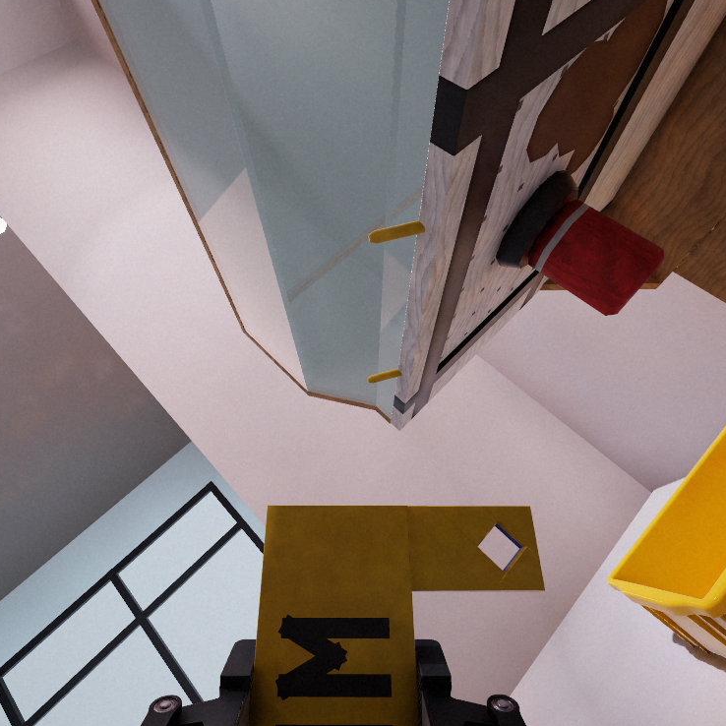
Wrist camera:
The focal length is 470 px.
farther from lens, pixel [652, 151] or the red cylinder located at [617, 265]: pixel [652, 151]
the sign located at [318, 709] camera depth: 0.13m
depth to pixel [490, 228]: 0.18m
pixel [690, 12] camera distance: 0.18m
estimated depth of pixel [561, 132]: 0.17m
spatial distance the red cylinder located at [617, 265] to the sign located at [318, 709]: 0.18m
